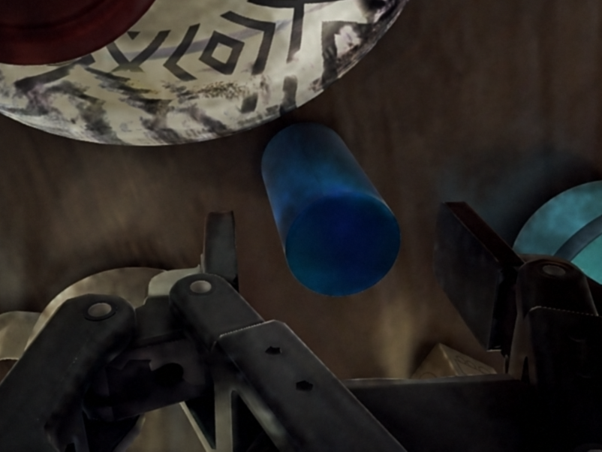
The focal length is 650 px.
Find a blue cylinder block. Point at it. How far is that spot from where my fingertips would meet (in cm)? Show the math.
Where the fingertips would meet: pixel (332, 231), depth: about 17.3 cm
Blue cylinder block: pixel (356, 234), depth: about 16.0 cm
Ahead = object depth - fingertip depth = 16.0 - 17.3 = -1.3 cm
Right of the fingertips: about 0.4 cm
Down from the fingertips: about 0.0 cm
Total distance = sqrt(ahead^2 + right^2 + down^2) = sqrt((-1.3)^2 + 0.4^2 + 0.0^2) = 1.4 cm
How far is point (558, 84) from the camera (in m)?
0.21
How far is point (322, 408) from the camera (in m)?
0.08
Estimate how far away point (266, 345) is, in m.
0.10
